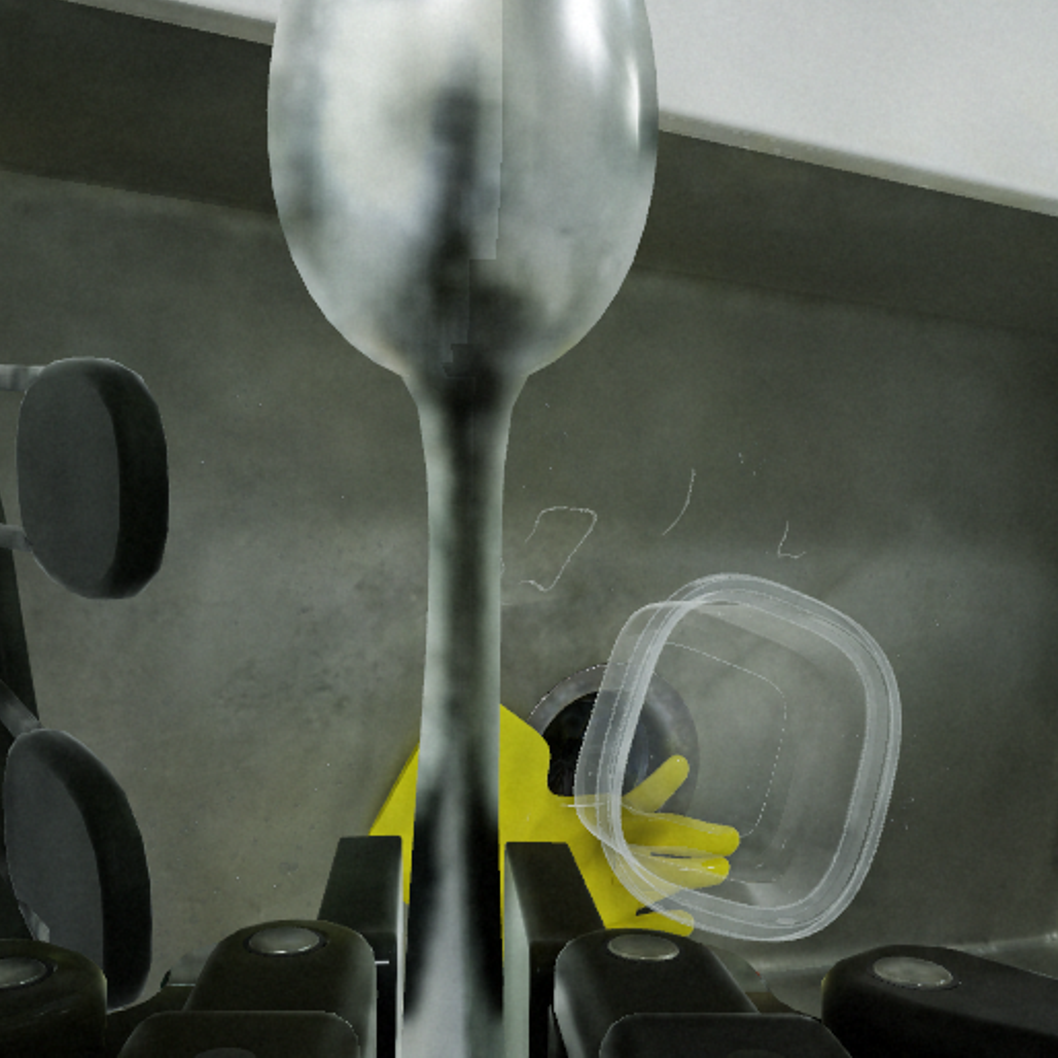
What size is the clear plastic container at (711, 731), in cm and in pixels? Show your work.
Physical size ≈ 17.8 cm
Edge pixels: (689, 926), (794, 588)
Apparent size = √((794 − 689)² + (926 − 588)²) = 354 px
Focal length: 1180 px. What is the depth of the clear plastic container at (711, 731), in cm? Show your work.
Depth = focal length × physical size ÷ apparent size = 1180 × 17.8 ÷ 354 = 59.3 cm
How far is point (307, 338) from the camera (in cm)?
55.4
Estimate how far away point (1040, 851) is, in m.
0.76
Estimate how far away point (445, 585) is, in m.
0.12
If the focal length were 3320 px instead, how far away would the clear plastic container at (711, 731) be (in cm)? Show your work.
Depth = focal length × physical size ÷ apparent size = 3320 × 17.8 ÷ 354 = 166.9 cm
